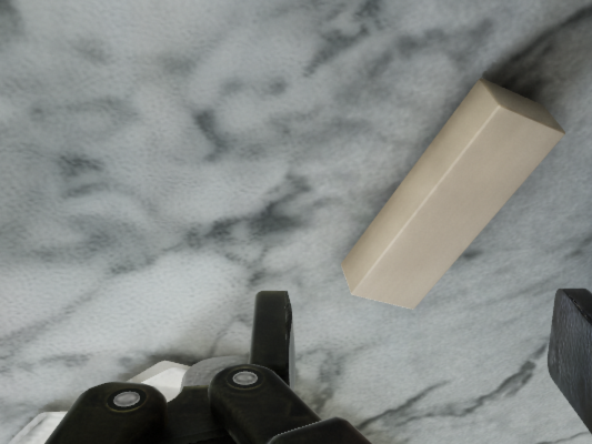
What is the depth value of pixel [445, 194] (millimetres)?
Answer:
207 millimetres from the camera.
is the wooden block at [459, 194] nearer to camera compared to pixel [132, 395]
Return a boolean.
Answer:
False
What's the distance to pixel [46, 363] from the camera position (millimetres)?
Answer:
Maybe 242 millimetres.
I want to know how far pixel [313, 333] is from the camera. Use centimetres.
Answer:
Maybe 26.0 centimetres.
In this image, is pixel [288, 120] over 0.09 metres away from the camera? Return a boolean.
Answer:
True
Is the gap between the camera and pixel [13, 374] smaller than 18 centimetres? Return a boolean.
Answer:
False
